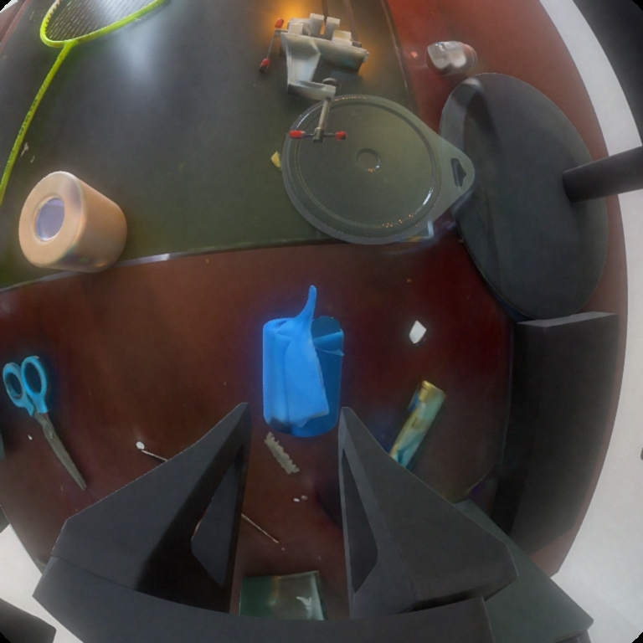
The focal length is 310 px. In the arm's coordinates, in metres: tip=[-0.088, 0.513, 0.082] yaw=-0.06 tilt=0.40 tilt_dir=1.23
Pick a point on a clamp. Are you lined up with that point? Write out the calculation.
Clamp: at (303, 39)
Going straight down, the gripper lands at: (287, 377)
Error right in the image ≈ -0.003 m
Error up in the image ≈ 0.246 m
Image right, in the arm's axes = (cos(yaw), sin(yaw)) = (cos(-0.06), sin(-0.06)) = (0.998, -0.060)
Image up, in the arm's axes = (-sin(yaw), cos(yaw)) = (0.060, 0.998)
Move = error right × image right + error up × image up = -0.003 × (0.998, -0.060) + 0.246 × (0.060, 0.998) = (0.012, 0.246) m
New position = tip + move = (-0.088, 0.513) + (0.012, 0.246) = (-0.076, 0.759) m
Length of the move = √(0.012² + 0.246²) = 0.246 m
Lined up (within 0.02 m)? 0.246 ≥ 0.02, so no
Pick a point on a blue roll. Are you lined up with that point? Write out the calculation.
Blue roll: at (299, 397)
Going straight down, the gripper lands at: (287, 377)
Error right in the image ≈ 0.006 m
Error up in the image ≈ -0.010 m
Image right, in the arm's axes = (cos(yaw), sin(yaw)) = (cos(-0.06), sin(-0.06)) = (0.998, -0.060)
Image up, in the arm's axes = (-sin(yaw), cos(yaw)) = (0.060, 0.998)
Move = error right × image right + error up × image up = 0.006 × (0.998, -0.060) + (-0.010) × (0.060, 0.998) = (0.005, -0.010) m
New position = tip + move = (-0.088, 0.513) + (0.005, -0.010) = (-0.083, 0.503) m
Length of the move = √(0.005² + (-0.010)²) = 0.011 m
Lined up (within 0.02 m)? 0.011 < 0.02, so yes
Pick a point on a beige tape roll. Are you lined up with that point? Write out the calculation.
Beige tape roll: at (69, 229)
Going straight down, the gripper lands at: (287, 377)
Error right in the image ≈ -0.129 m
Error up in the image ≈ 0.078 m
Image right, in the arm's axes = (cos(yaw), sin(yaw)) = (cos(-0.06), sin(-0.06)) = (0.998, -0.060)
Image up, in the arm's axes = (-sin(yaw), cos(yaw)) = (0.060, 0.998)
Move = error right × image right + error up × image up = -0.129 × (0.998, -0.060) + 0.078 × (0.060, 0.998) = (-0.124, 0.086) m
New position = tip + move = (-0.088, 0.513) + (-0.124, 0.086) = (-0.212, 0.599) m
Length of the move = √((-0.124)² + 0.086²) = 0.151 m
Lined up (within 0.02 m)? 0.151 ≥ 0.02, so no
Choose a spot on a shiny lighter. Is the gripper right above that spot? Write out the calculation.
Shiny lighter: at (433, 400)
Going straight down, the gripper lands at: (287, 377)
Error right in the image ≈ 0.114 m
Error up in the image ≈ -0.032 m
Image right, in the arm's axes = (cos(yaw), sin(yaw)) = (cos(-0.06), sin(-0.06)) = (0.998, -0.060)
Image up, in the arm's axes = (-sin(yaw), cos(yaw)) = (0.060, 0.998)
Move = error right × image right + error up × image up = 0.114 × (0.998, -0.060) + (-0.032) × (0.060, 0.998) = (0.112, -0.039) m
New position = tip + move = (-0.088, 0.513) + (0.112, -0.039) = (0.024, 0.474) m
Length of the move = √(0.112² + (-0.039)²) = 0.119 m
Lined up (within 0.02 m)? 0.119 ≥ 0.02, so no
